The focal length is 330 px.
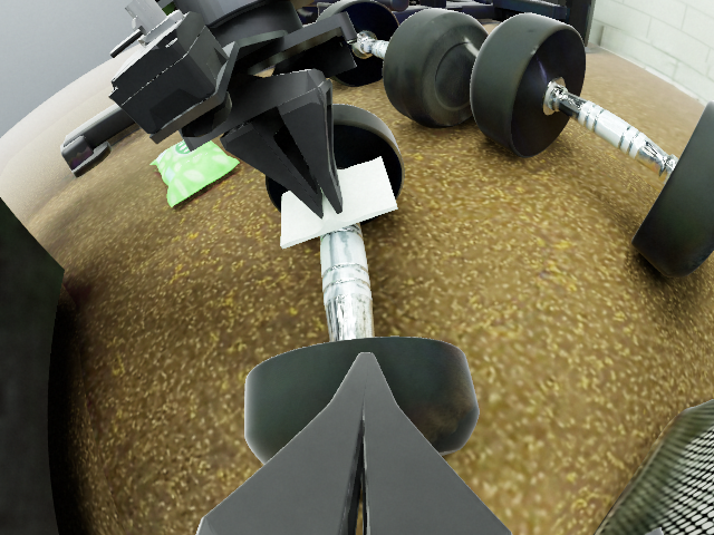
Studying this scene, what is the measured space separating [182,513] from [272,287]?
190 millimetres

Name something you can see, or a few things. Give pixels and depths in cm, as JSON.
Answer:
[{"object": "large black dumbbell", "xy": [540, 58], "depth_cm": 22.8}, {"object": "green wet wipe packet", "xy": [194, 166], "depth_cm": 34.3}]

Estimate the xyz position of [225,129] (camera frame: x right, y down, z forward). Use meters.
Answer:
(-0.060, -0.063, 0.134)

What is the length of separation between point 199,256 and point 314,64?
0.211 m

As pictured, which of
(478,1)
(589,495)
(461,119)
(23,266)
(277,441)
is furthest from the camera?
(478,1)

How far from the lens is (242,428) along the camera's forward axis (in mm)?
194

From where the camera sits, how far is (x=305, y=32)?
11.1 cm

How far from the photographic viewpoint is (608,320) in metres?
0.210

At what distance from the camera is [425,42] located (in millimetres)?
274

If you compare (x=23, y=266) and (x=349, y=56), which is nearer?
(x=349, y=56)

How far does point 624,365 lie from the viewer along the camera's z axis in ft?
0.609

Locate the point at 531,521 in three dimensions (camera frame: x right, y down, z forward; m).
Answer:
(0.106, 0.154, 0.138)

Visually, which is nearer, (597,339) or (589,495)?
(589,495)

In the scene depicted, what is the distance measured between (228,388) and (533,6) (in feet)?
3.834

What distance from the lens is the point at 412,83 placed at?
30.4cm

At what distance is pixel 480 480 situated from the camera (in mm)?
160

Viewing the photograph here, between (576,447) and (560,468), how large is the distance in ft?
0.060

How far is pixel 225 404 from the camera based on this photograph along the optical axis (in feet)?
0.672
